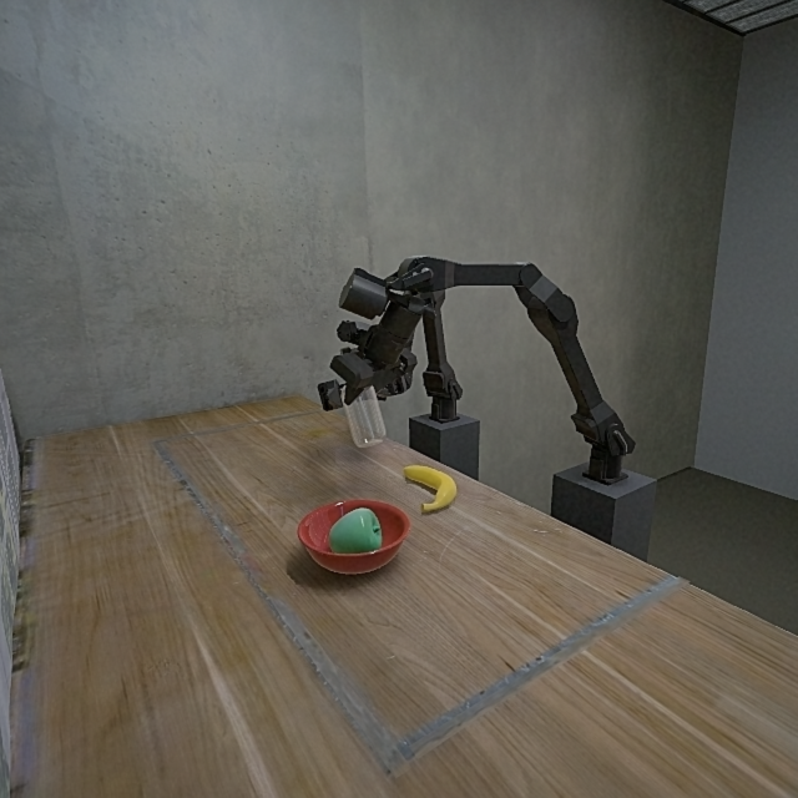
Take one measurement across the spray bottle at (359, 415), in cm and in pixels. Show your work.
Actual size ≈ 6.1 cm
Edges: (346, 419), (380, 409)
Size in pixels = √((380 − 346)² + (419 − 409)²) = 35 px
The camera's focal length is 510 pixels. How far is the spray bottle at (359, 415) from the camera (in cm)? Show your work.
Distance from the camera = focal length × actual size / size in pixels = 510 × 6.1 / 35 = 88.9 cm
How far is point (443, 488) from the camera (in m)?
0.904
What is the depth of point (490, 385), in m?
2.158
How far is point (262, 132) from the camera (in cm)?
148.2
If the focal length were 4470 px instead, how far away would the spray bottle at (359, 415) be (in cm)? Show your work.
Distance from the camera = focal length × actual size / size in pixels = 4470 × 6.1 / 35 = 779.1 cm
